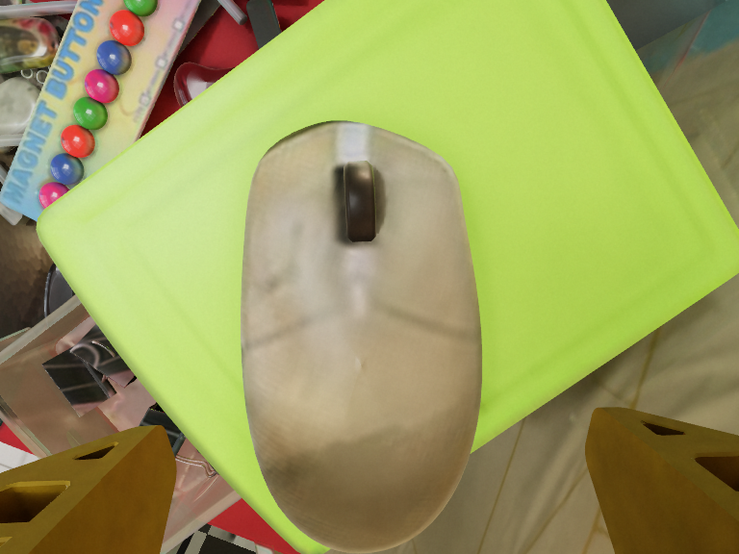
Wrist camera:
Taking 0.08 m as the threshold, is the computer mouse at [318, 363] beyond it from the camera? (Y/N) Y
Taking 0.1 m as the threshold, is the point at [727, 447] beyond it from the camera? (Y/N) N
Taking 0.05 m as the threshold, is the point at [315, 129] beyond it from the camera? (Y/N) Y
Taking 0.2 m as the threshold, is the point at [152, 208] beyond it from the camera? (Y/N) N
